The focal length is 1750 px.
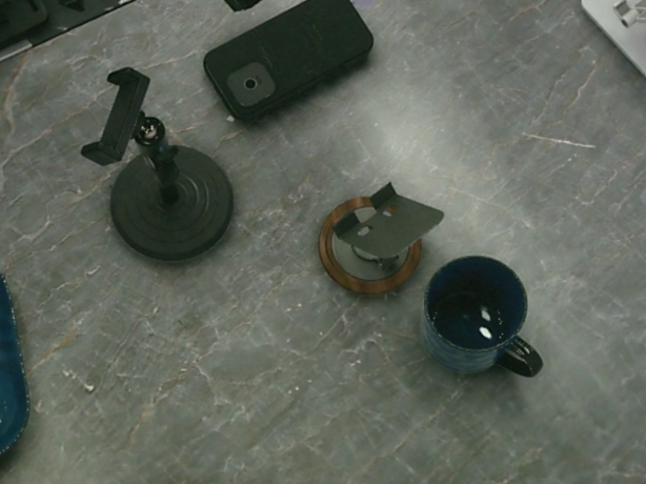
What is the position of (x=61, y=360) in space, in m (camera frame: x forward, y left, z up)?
(1.570, 0.235, -0.106)

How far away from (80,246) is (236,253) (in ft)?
0.47

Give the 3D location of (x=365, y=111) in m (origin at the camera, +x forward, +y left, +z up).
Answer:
(1.658, -0.040, 0.124)

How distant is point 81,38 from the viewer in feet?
5.48

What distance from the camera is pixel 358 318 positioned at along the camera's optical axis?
1.59 metres

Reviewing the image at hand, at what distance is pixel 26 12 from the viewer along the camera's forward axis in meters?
1.66

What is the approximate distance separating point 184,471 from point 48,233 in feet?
0.84

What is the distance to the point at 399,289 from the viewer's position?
1.60 meters

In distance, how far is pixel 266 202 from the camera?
1625 mm

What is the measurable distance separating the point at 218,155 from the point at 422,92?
204 mm

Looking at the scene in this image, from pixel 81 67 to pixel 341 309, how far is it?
0.34 metres

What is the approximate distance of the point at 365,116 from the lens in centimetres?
165.6

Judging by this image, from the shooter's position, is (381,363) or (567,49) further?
(567,49)

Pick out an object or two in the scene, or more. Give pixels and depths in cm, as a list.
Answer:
- black phone stand (155, 210): 159.4 cm
- dark blue mug (458, 313): 159.0 cm
- round phone stand (370, 249): 149.6 cm
- white phone stand (619, 11): 164.3 cm

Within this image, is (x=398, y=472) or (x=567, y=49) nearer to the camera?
(x=398, y=472)

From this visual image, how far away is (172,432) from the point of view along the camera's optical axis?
1.55m

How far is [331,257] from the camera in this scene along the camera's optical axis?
1.60m
